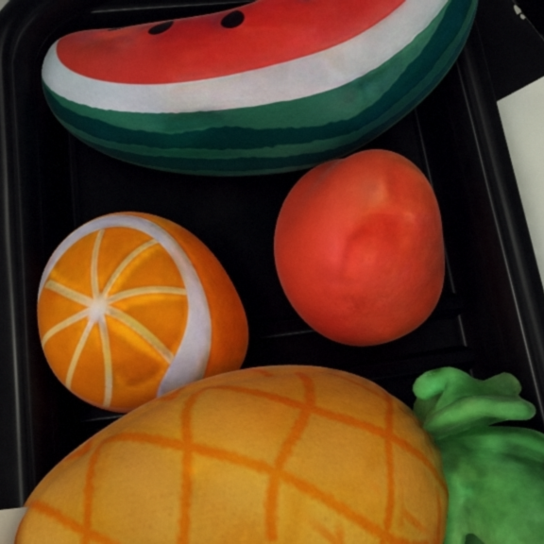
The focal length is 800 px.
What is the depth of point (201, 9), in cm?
25.9
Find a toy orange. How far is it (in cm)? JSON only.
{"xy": [126, 287], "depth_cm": 19.5}
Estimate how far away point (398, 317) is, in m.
0.22
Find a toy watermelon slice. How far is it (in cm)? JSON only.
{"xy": [241, 88], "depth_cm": 21.4}
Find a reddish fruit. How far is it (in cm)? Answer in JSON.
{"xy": [378, 248], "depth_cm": 20.5}
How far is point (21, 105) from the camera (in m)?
0.23
